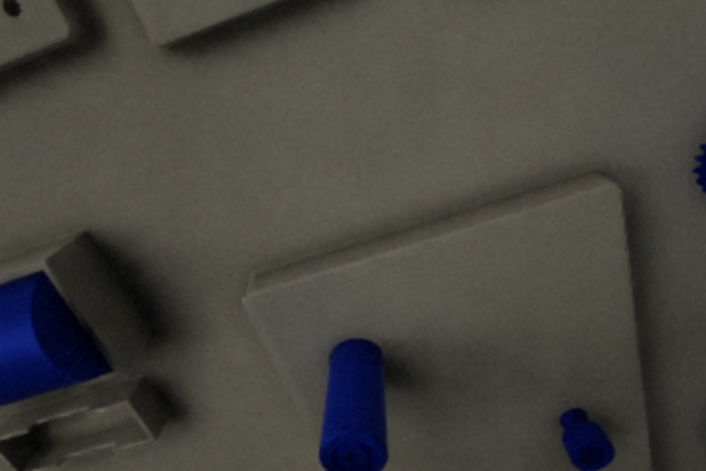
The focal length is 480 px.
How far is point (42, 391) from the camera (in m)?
0.13
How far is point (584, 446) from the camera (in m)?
0.14
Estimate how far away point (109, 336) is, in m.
0.14
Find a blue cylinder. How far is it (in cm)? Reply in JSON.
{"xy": [363, 434], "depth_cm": 10.7}
